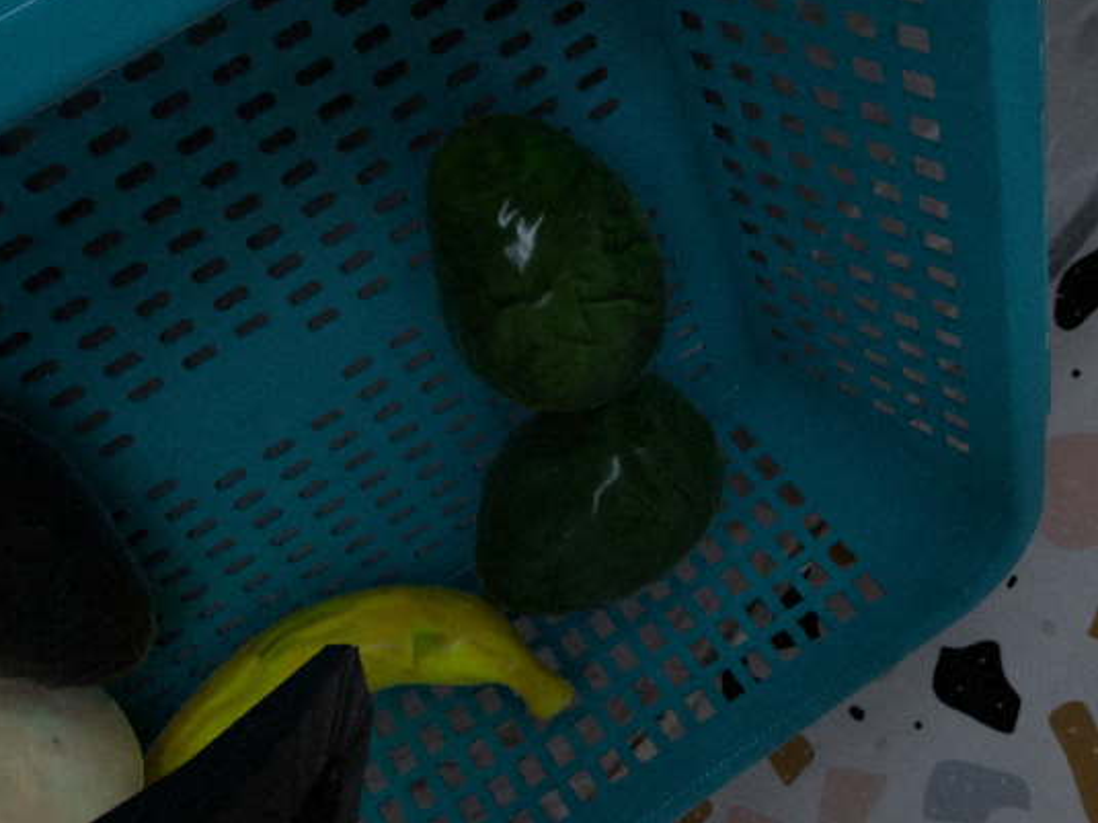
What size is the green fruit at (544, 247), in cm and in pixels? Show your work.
Actual span ≈ 7.1 cm
Endpoints: (517, 113), (577, 409)
Apparent span = √((577 − 517)² + (409 − 113)²) = 302 px
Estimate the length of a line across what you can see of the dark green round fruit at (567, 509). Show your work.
Actual span ≈ 7.7 cm
Endpoints: (474, 539), (724, 459)
Apparent span = √((724 − 474)² + (539 − 459)²) = 262 px
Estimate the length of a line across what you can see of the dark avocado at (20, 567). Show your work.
Actual span ≈ 6.2 cm
Endpoints: (20, 421), (20, 684)
Apparent span = 684 − 421 = 263 px
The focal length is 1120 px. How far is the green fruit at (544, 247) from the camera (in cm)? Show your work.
Distance from the camera = focal length × actual span / apparent span = 1120 × 7.1 / 302 = 26.3 cm
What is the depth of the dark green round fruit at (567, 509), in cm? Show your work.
Distance from the camera = focal length × actual span / apparent span = 1120 × 7.7 / 262 = 32.9 cm
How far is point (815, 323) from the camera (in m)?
0.33
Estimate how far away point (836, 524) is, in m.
0.35
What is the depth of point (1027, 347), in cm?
27.2
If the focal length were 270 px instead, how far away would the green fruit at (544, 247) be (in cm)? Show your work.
Distance from the camera = focal length × actual span / apparent span = 270 × 7.1 / 302 = 6.3 cm
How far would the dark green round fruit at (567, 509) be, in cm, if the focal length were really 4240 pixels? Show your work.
Distance from the camera = focal length × actual span / apparent span = 4240 × 7.7 / 262 = 124.6 cm
